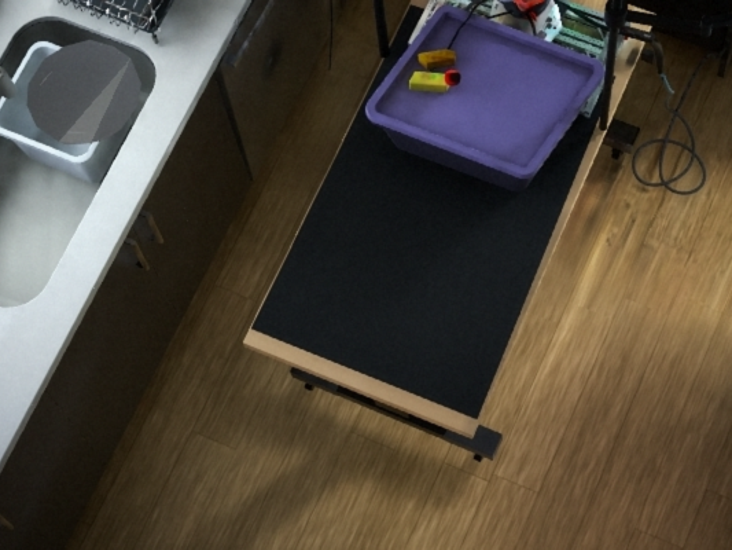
Depth reading at the purple plastic tray at column 528, row 94?
4.29 metres.
distance from the spot at column 639, row 40 to the purple plastic tray at column 528, row 94?
0.43 metres.
Please tell me the depth of the spot at column 84, row 178 as seen from the camera.
4.55 metres.
Could you estimate how far the spot at column 282, row 37 is from the camera?
4.88 metres.
